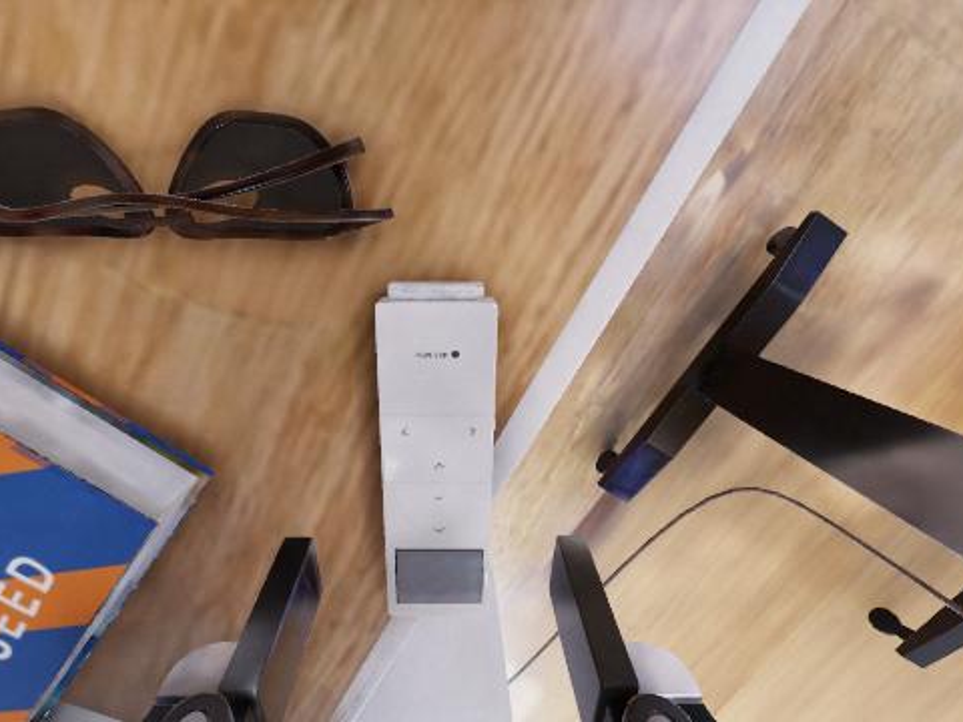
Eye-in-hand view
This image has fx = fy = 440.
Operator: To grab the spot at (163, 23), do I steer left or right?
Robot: left
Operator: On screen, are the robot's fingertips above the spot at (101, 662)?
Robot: yes
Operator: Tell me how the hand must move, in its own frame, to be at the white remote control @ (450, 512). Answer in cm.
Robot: 0.5 cm to the right; 2.2 cm down; 3.6 cm forward
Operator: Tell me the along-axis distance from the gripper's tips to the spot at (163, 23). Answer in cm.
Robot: 7.4 cm
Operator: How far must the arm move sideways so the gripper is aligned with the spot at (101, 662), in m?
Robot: 0.159 m to the left
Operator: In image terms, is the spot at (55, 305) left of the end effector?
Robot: yes
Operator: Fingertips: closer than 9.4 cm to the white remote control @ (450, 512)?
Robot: yes
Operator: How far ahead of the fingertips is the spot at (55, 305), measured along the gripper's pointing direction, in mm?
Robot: 62 mm
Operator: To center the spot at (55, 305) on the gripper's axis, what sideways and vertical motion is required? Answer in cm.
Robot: 13.9 cm to the left; 5.2 cm up
